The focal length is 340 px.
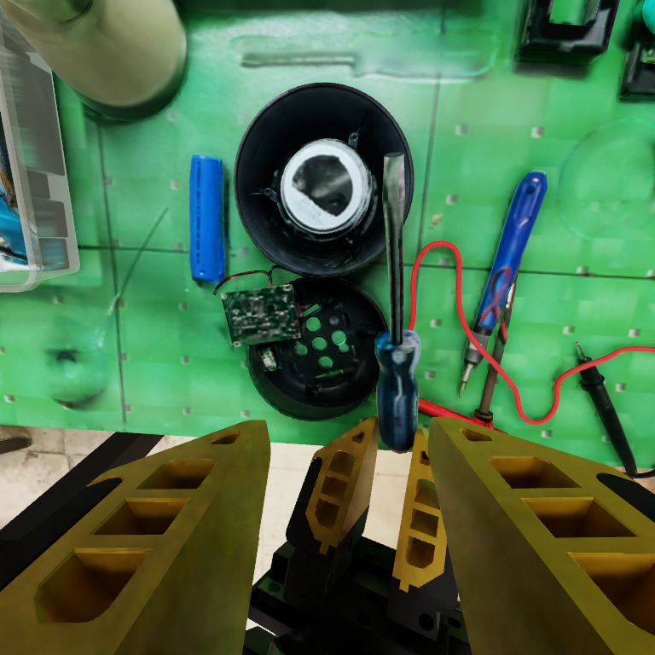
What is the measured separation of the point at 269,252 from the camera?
19.4 cm

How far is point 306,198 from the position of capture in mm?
192

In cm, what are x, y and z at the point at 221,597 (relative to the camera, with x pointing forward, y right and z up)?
(6.1, -1.9, -4.8)

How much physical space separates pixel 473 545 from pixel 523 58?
0.823 feet

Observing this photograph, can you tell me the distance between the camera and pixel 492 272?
0.22 metres

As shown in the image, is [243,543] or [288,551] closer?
[243,543]

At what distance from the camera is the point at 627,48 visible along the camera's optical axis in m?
0.20

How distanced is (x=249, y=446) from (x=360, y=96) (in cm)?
17.4

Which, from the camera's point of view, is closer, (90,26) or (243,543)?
(243,543)

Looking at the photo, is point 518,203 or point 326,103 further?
point 518,203

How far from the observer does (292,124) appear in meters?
0.20

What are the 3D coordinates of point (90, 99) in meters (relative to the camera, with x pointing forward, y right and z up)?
(0.196, -0.137, 0.132)

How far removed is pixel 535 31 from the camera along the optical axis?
0.608 feet

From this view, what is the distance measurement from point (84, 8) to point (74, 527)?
0.689 feet

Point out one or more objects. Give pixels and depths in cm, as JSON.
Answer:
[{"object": "green circuit board", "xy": [255, 316], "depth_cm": 22.1}, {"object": "blue screwdriver", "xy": [399, 421], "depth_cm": 16.0}]

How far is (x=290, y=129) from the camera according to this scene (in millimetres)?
204

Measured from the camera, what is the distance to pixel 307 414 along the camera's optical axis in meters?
0.25

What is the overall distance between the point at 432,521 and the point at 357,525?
0.147 ft
